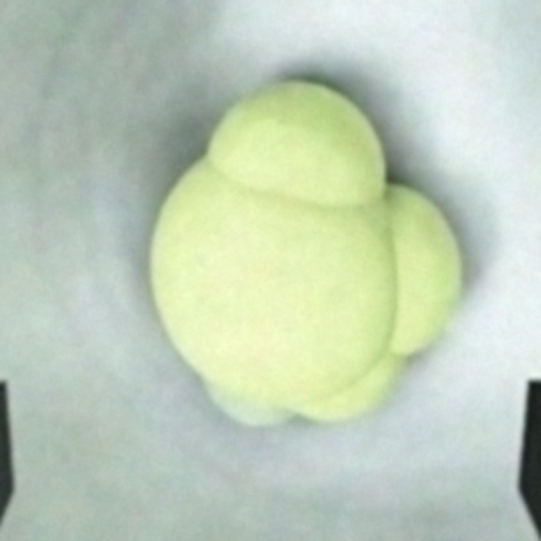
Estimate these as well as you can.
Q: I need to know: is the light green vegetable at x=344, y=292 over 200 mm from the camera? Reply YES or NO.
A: NO.
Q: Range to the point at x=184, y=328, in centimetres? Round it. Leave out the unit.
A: 15
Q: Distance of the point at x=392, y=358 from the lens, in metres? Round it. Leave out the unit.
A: 0.16
